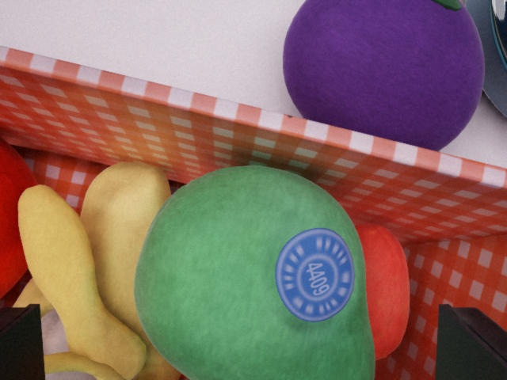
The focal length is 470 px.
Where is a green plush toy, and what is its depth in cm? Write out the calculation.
Location: (301, 283)
Edges: (135, 272), (365, 272)
Size in pixels = 365 - 135 = 230 px
True size ≈ 5.8 cm
Depth = focal length * true size / size in pixels = 470 * 5.8 / 230 = 11.9 cm
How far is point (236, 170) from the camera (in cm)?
12.4
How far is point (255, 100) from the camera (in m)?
0.205
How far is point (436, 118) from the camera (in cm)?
15.6
